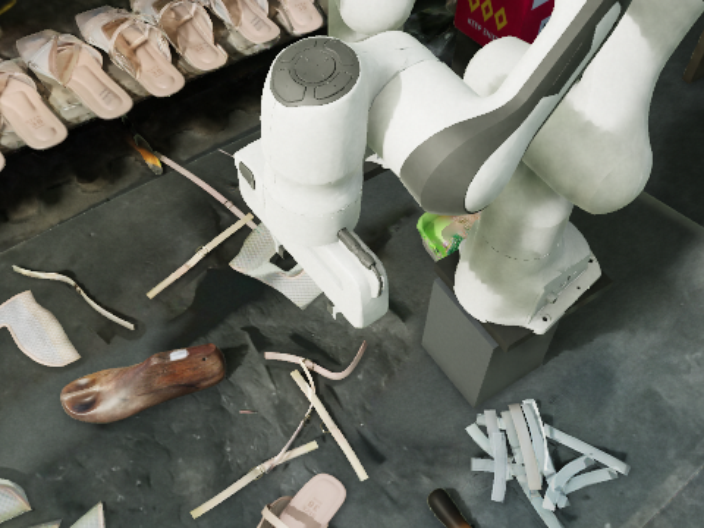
Tell me the distance between the camera and the off-white strip seen at (x=512, y=430). (in meters) Answer in JSON.
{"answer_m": 1.34}
Tell me the distance between the camera and the point at (x=9, y=517). (in meters) Answer in JSON.
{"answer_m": 1.24}
Tell me the distance between the camera and the point at (x=166, y=477). (in meters) Answer in JSON.
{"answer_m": 1.28}
Tell me the distance between the camera and the point at (x=521, y=398). (in meters) Answer in JSON.
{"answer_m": 1.38}
